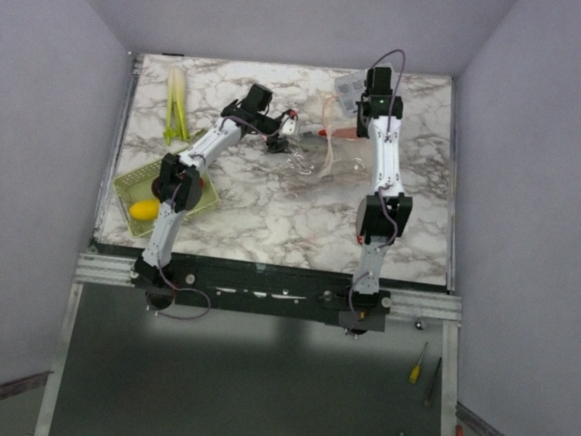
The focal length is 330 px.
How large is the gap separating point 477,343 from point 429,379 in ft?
0.592

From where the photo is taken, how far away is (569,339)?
0.584 m

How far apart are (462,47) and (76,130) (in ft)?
4.034

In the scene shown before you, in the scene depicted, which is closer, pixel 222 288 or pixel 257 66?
pixel 222 288

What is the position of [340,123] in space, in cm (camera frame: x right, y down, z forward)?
(17.2, -32.5, 113.4)

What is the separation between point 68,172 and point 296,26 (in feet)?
2.740

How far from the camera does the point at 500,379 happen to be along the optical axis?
0.771 meters

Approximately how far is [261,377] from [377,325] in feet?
1.238

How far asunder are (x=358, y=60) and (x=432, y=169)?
45.3 cm

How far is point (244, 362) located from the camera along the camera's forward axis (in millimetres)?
991

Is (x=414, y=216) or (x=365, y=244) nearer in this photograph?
(x=365, y=244)

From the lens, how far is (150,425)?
0.967 m

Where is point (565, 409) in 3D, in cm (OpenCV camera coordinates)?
(47.9, 33.4, 57.7)

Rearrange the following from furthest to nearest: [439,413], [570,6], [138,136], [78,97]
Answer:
[138,136], [78,97], [439,413], [570,6]

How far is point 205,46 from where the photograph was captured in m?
1.162

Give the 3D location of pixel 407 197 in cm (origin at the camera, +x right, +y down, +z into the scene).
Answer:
(22.9, -3.9, 64.9)

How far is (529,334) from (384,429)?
493 millimetres

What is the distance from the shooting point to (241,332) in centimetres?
100.8

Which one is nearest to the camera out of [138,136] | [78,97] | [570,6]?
[570,6]

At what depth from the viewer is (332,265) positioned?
103.9 centimetres

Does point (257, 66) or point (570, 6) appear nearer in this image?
point (570, 6)

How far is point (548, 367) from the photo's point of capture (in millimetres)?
626

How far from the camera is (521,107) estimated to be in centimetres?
79.0
